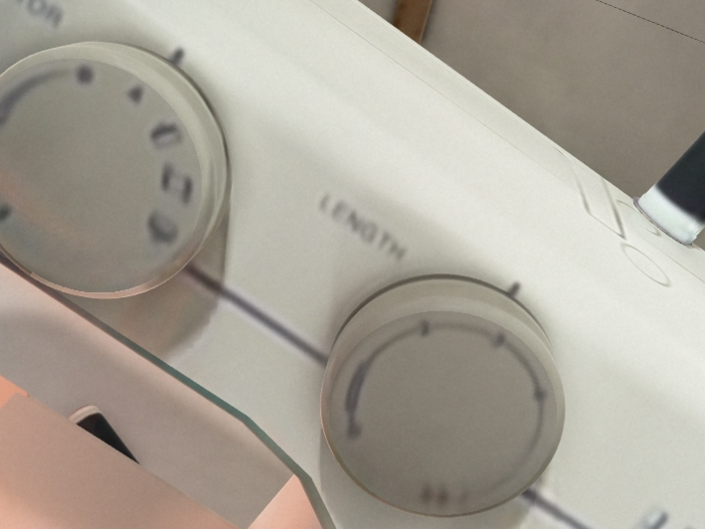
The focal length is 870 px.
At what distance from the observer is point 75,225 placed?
14.5 centimetres

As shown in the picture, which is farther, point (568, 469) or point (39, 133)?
point (568, 469)

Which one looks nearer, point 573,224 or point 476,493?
point 476,493

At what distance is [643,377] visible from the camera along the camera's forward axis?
16.2cm

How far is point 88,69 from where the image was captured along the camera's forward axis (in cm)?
13.9

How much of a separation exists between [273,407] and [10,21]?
85 millimetres

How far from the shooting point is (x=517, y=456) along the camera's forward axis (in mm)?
152

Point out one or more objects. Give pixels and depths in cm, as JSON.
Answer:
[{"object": "black thread spool", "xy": [704, 171], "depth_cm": 22.6}]

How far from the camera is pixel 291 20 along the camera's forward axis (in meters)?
0.178

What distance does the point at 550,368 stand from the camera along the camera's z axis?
14.8cm

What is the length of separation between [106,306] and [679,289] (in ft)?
0.400

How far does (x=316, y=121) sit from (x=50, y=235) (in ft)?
0.163

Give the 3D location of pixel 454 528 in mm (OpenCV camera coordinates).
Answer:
(21, 53, 175)

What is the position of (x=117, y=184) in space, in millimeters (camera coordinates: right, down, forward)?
(-38, -13, 142)

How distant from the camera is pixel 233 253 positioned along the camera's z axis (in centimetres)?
16.2

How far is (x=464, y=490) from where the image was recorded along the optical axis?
0.155 metres

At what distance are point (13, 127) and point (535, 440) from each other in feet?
0.336
